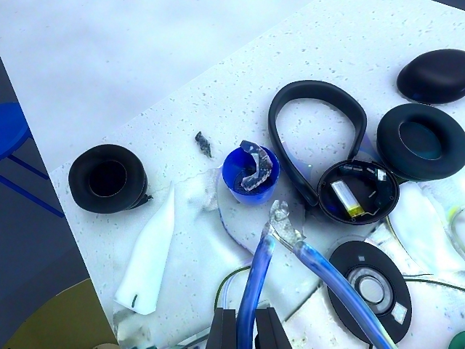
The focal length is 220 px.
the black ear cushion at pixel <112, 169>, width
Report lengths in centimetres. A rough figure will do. The black ear cushion at pixel <112, 169>: about 9 cm.
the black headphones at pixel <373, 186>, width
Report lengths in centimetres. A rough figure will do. The black headphones at pixel <373, 186>: about 10 cm.
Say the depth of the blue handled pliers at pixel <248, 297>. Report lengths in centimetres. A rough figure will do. 14 cm, roughly.
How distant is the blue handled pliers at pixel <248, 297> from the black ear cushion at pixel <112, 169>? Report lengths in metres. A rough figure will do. approx 0.24 m
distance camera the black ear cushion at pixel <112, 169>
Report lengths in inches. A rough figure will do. It's roughly 12 in from the lens.
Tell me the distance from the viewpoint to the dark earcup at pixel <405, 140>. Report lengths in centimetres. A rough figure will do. About 26 cm.
